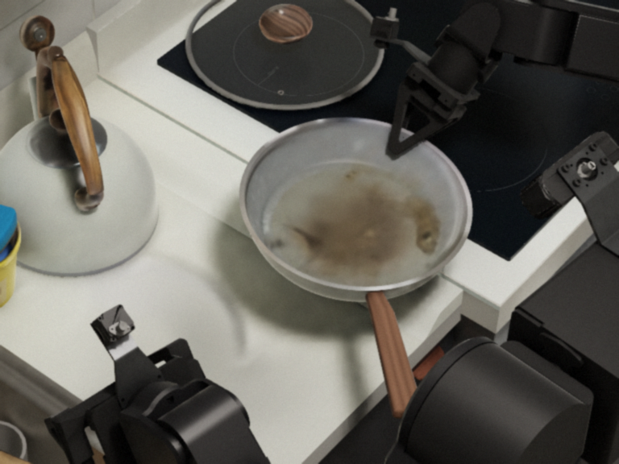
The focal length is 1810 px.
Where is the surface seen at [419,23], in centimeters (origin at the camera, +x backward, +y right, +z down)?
(-230.3, 14.0, -26.5)

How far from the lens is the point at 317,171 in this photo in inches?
79.49

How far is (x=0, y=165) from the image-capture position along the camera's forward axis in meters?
2.02

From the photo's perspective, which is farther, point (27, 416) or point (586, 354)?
point (27, 416)

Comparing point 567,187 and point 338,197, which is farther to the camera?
point 338,197

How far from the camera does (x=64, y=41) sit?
2168 millimetres

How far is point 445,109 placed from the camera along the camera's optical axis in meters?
1.95

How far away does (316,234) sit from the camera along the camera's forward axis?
195.6 cm

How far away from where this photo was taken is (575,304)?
145.5cm

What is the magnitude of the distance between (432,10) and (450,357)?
3.243 feet

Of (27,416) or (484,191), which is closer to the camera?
(27,416)

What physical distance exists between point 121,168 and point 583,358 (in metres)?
0.74

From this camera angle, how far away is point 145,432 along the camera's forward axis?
149.3 centimetres

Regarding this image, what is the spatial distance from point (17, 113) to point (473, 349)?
0.89 metres

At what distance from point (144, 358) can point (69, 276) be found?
0.49 metres

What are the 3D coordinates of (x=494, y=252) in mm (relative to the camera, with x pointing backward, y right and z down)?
(-2030, 208, 23)

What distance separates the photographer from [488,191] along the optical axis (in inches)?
82.39

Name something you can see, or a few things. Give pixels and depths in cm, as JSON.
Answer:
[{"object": "white kettle", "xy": [55, 219], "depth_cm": 197.8}, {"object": "grey frying pan", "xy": [371, 250], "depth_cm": 194.7}]
